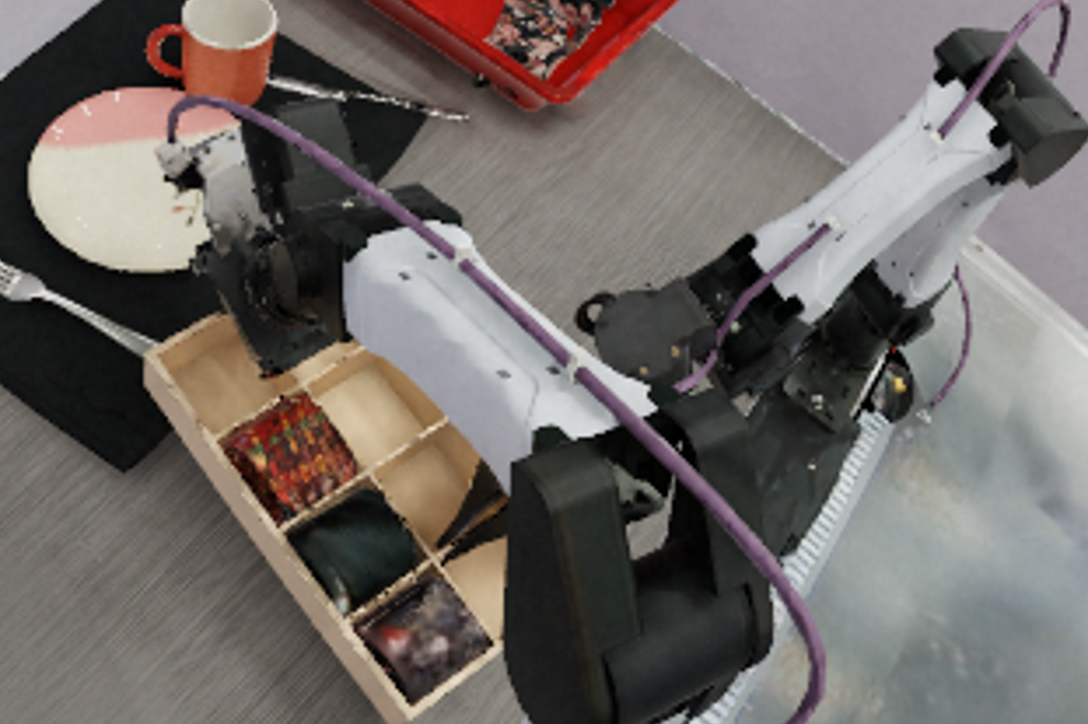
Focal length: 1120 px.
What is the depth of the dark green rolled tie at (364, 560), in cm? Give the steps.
Real span: about 6.6 cm
Edges: (328, 510), (386, 590)
Span in pixels = sqrt((386 - 328)^2 + (590 - 510)^2) = 99 px
Depth = focal length * real span / span in pixels = 1120 * 6.6 / 99 = 74.7 cm
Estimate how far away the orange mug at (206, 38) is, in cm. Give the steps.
Real span: about 10.5 cm
Edges: (158, 29), (272, 51)
Span in pixels = sqrt((272 - 158)^2 + (51 - 29)^2) = 116 px
Depth = focal length * real span / span in pixels = 1120 * 10.5 / 116 = 101.4 cm
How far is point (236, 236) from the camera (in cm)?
71.5
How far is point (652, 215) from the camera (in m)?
1.073
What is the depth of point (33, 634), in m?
0.749
